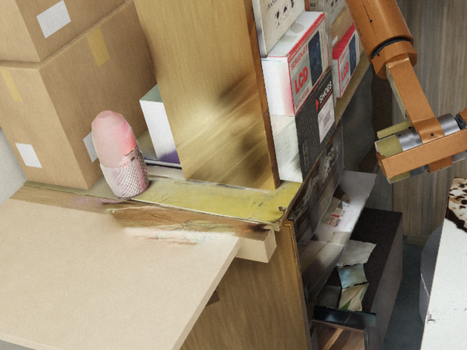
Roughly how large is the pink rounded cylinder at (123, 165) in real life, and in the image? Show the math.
True span ~ 15.2 cm
Opposite edges: (105, 110), (133, 195)
Apparent span = sqrt((133 - 105)**2 + (195 - 110)**2) = 89 px
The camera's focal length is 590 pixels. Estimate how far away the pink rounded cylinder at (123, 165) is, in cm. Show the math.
Distance from the camera = focal length * true span / apparent span = 590 * 15.2 / 89 = 100.8 cm
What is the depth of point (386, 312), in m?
1.388
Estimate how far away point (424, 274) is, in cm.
150.6
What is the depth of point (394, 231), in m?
1.360
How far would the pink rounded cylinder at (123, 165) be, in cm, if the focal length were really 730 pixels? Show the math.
Distance from the camera = focal length * true span / apparent span = 730 * 15.2 / 89 = 124.7 cm
